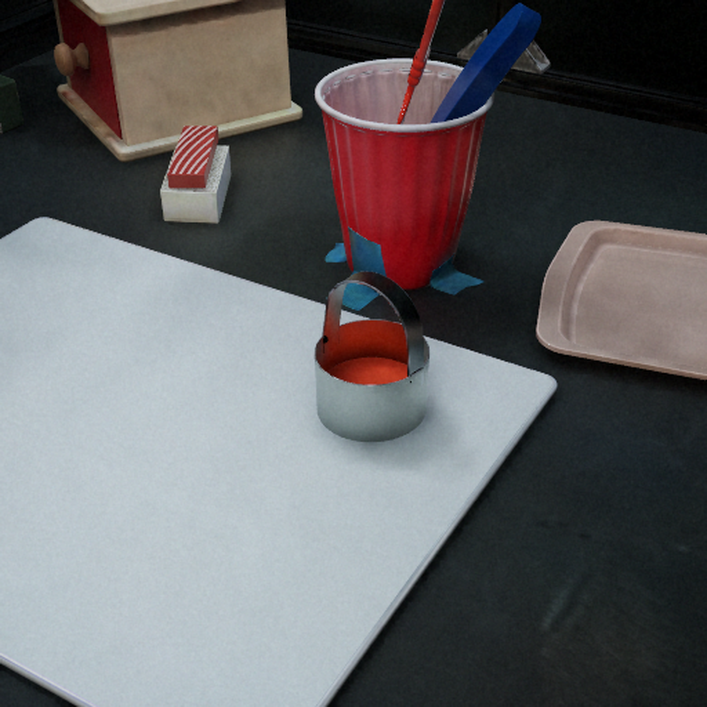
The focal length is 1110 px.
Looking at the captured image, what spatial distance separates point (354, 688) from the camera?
16.55 inches

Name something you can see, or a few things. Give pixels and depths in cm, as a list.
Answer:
- flat tray [608,285]: 64.8 cm
- silver metal container [333,396]: 52.2 cm
- toy sushi topping [184,166]: 71.3 cm
- blue utensil handle [510,31]: 56.8 cm

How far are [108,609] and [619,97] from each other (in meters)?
0.583

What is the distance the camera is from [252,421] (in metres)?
0.543

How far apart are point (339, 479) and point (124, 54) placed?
1.294 ft

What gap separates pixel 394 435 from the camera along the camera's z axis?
0.530 meters

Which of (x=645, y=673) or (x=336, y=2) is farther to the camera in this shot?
(x=336, y=2)

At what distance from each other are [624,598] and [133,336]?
0.975ft

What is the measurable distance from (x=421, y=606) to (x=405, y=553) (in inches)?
1.04

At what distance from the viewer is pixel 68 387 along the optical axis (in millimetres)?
567

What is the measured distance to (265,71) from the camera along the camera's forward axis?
823 mm

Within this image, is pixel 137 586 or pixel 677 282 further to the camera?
pixel 677 282

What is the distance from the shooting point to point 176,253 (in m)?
0.689

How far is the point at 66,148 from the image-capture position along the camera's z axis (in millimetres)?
817

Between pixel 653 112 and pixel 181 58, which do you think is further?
pixel 653 112

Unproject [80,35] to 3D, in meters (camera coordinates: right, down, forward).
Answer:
(-0.200, -0.234, 0.815)

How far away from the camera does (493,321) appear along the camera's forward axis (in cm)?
62.3

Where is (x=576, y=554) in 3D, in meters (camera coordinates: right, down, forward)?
(0.096, 0.086, 0.476)
